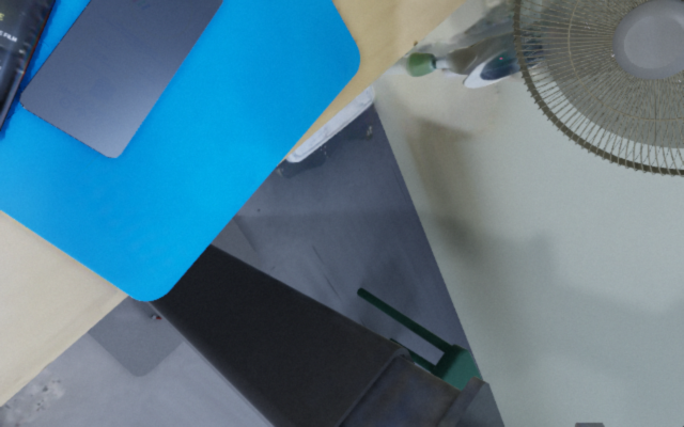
<question>How far away does the standing fan at (619,41) sit from the point where this was shot, in cm?</question>
<answer>~53.4 centimeters</answer>
<question>Between the dark grey rectangular sheet at (99,63) and the standing fan at (619,41), what's the distance, in cm?</question>
<answer>~55.5 centimeters</answer>
<question>How much distance lies between the blue mat at (185,193) and the spot at pixel (203,389), point to point, in cm?</question>
<answer>~108.6 centimeters</answer>
<question>How far off is the dark grey rectangular sheet at (99,63) from whoever took this picture, in cm?</question>
<answer>~29.4 centimeters</answer>
<question>Tell me how far it is between the spot at pixel (323,140) and the spot at pixel (358,135). Report lengths in cm.</question>
<answer>~19.3 centimeters</answer>
<question>Which of the spot at pixel (277,75) or the spot at pixel (358,135) is the shorter distance from the camera?</question>
<answer>the spot at pixel (277,75)</answer>
